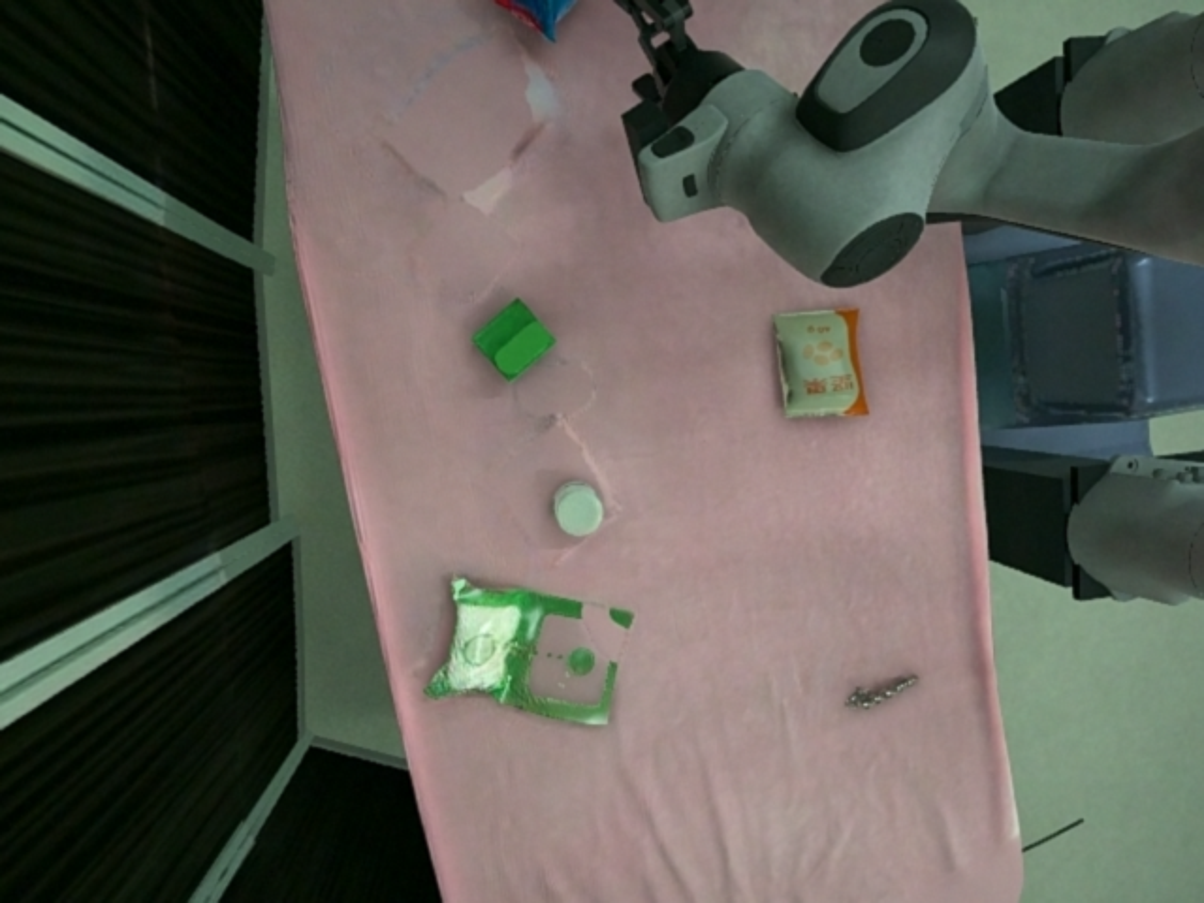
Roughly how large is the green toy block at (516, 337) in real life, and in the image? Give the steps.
Physical size ≈ 6.7 cm
Edges: (490, 361), (537, 319)
Size in the image = √((537 − 490)² + (361 − 319)²) = 63 px
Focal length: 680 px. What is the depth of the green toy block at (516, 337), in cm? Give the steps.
Depth = focal length × physical size / size in the image = 680 × 6.7 / 63 = 72.3 cm
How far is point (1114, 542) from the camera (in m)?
0.788
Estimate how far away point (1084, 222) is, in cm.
44.9
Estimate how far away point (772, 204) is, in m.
0.468
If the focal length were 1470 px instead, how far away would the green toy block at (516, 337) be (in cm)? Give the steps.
Depth = focal length × physical size / size in the image = 1470 × 6.7 / 63 = 156.3 cm
